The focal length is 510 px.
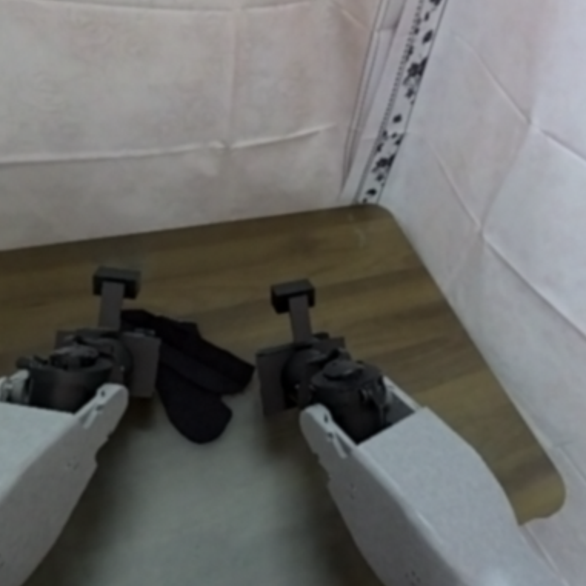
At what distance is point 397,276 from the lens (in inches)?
34.30

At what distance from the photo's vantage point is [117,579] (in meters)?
0.560

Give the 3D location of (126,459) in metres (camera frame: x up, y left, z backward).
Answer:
(-0.189, 0.178, -0.635)

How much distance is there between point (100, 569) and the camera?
1.851 feet

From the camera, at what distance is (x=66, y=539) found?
0.579m

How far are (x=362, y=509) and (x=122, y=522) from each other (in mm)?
310

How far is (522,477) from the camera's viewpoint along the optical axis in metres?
0.665

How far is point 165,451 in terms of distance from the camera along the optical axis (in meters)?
0.644

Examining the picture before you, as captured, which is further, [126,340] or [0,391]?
[126,340]

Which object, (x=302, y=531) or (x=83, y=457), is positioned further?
(x=302, y=531)

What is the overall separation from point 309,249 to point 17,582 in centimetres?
60.1

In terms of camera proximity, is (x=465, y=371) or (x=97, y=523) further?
(x=465, y=371)

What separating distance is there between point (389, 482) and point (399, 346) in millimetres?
422

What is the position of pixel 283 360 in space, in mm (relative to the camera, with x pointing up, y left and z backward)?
(-73, 2, -564)

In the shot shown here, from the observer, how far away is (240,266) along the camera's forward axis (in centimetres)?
83.9

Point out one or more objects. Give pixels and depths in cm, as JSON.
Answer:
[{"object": "dark sock", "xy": [203, 414], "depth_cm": 67.1}]

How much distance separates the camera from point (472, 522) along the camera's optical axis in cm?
35.9

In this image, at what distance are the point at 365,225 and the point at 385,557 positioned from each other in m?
0.647
